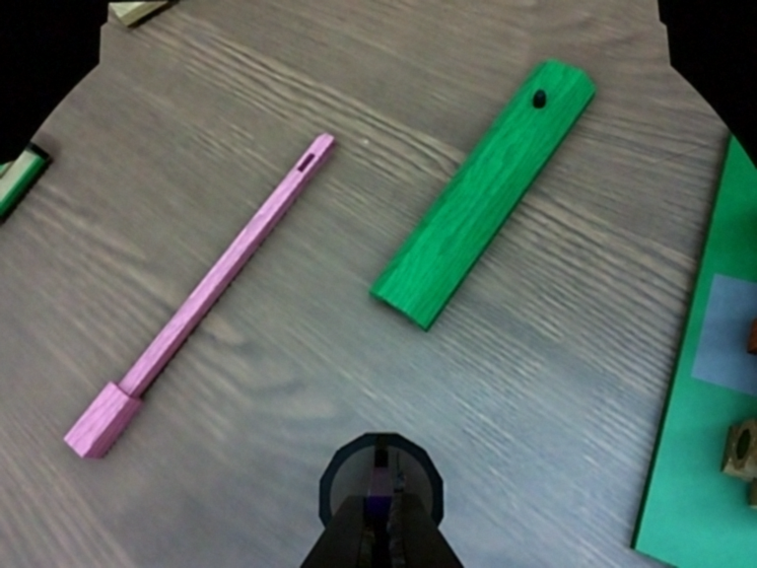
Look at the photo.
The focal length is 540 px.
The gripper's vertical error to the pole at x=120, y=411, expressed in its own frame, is 3.2 inches down.
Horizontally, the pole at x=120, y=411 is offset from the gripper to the left.
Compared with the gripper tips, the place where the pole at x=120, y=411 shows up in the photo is higher.
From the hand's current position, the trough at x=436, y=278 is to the right.
